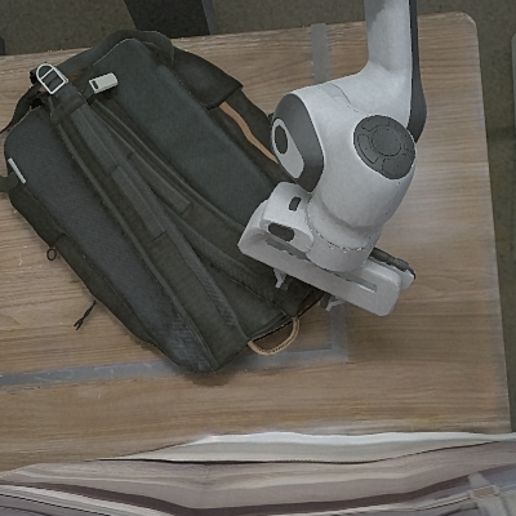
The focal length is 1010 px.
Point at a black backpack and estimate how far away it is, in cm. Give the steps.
Position in the image: (185, 192)
Opposite edges: (31, 69), (304, 313)
Apparent size = sqrt((304 - 31)**2 + (313 - 69)**2) = 366 px
Physical size ~ 48.5 cm
Distance from the camera = focal length * physical size / apparent size = 1010 * 48.5 / 366 = 133.8 cm
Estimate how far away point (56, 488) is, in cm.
115.8
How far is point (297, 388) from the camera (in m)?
1.38
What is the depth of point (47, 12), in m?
2.38
